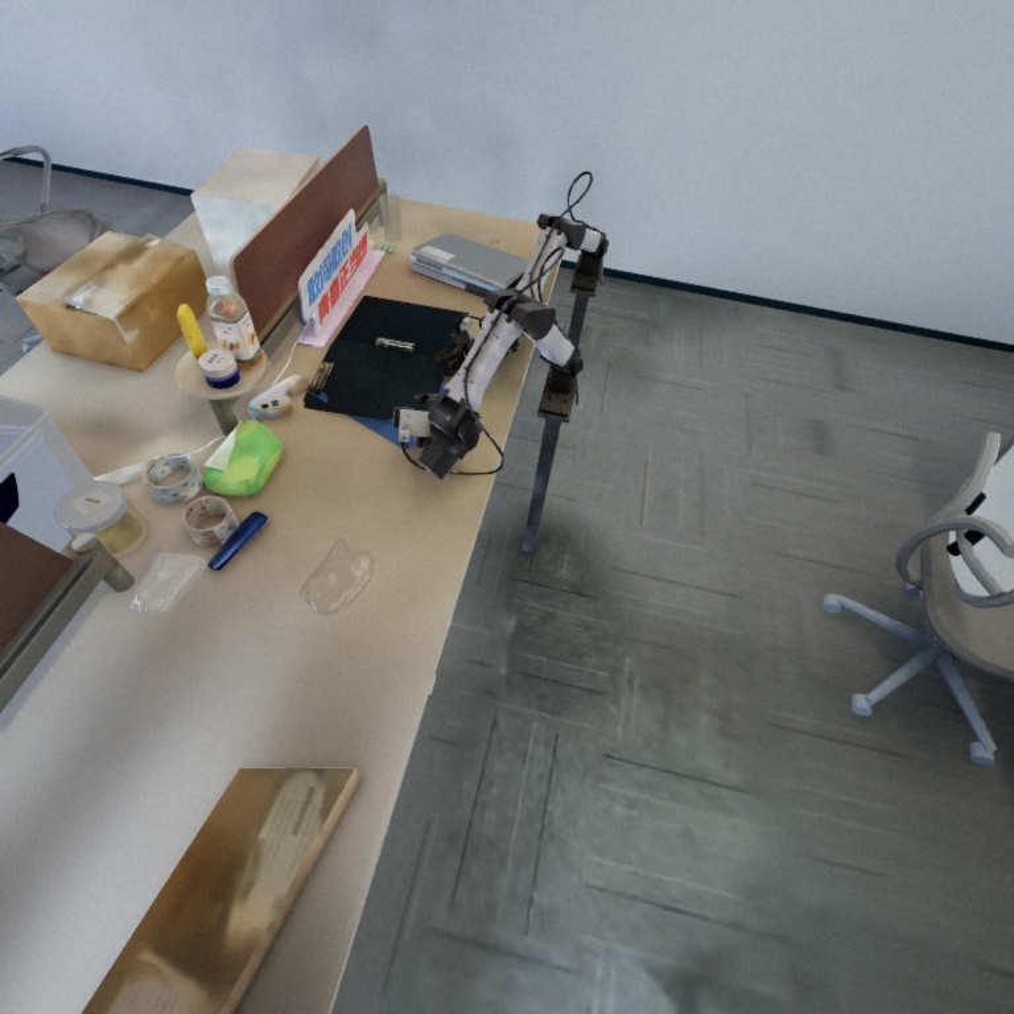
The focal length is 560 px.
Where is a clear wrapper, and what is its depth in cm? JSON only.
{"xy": [169, 568], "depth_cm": 103.1}
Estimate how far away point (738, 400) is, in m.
2.622
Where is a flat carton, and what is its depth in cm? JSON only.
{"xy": [217, 905], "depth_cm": 71.6}
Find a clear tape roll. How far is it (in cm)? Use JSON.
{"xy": [153, 469], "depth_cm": 115.3}
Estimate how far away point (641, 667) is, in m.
1.808
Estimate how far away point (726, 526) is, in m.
2.177
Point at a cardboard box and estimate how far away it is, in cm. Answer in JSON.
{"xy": [120, 276], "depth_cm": 132.2}
